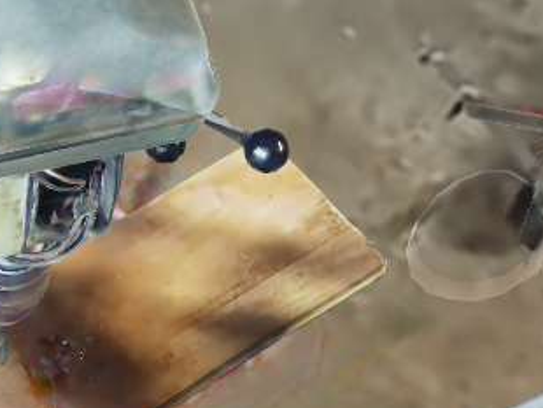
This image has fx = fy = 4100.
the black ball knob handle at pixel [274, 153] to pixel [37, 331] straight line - 41 centimeters
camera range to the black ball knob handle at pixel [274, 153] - 231 centimeters
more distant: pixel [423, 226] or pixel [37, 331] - pixel [423, 226]
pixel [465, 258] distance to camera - 401 centimeters
